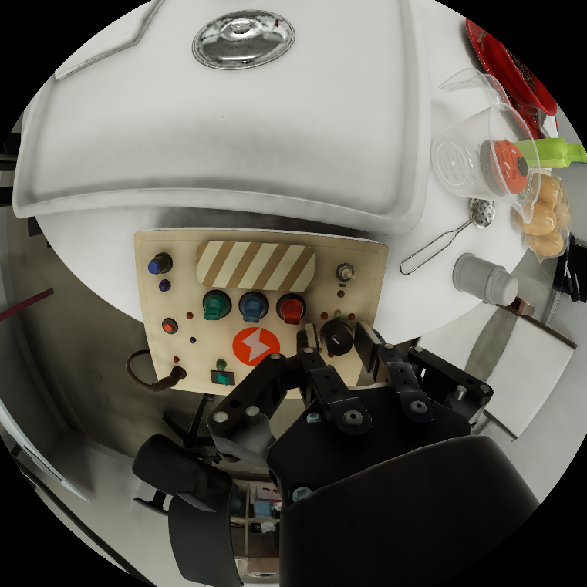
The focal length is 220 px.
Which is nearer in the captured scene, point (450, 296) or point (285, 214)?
point (285, 214)

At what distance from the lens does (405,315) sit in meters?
0.211

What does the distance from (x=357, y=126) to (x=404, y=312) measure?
0.181m

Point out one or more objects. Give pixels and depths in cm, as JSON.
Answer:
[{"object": "metal strainer spoon", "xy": [491, 217], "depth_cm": 17.3}, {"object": "silver lid", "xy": [247, 51], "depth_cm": 10.4}, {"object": "desk chair", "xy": [163, 463], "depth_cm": 74.4}, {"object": "white tray", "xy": [286, 155], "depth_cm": 15.0}, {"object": "grey container", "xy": [484, 273], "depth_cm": 15.6}, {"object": "clear measuring cup", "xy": [487, 152], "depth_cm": 8.6}]

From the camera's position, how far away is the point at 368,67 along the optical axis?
121 millimetres

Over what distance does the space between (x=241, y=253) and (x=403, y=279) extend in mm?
151

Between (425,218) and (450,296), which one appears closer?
(425,218)

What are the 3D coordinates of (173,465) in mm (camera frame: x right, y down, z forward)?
(-587, 841, 756)

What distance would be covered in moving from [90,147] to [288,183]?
0.678 ft

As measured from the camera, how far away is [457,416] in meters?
0.067

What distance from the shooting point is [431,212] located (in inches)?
6.95

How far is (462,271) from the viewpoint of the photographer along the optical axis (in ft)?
0.606

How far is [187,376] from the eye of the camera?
0.180 m

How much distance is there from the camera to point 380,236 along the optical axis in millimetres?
182

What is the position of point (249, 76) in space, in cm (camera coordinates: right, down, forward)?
(-3.6, -17.9, 12.1)

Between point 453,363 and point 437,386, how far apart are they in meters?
0.898

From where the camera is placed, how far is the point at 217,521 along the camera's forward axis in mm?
622
